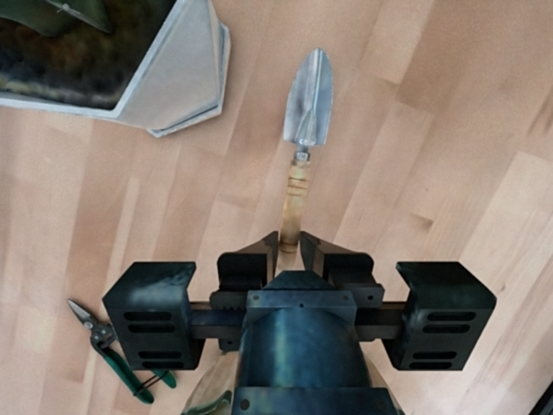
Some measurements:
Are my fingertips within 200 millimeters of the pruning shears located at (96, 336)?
No.

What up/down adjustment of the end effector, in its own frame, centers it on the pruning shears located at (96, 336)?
Down 154 millimeters.

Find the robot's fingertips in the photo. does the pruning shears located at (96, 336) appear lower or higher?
Lower.

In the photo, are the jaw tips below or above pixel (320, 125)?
Below.

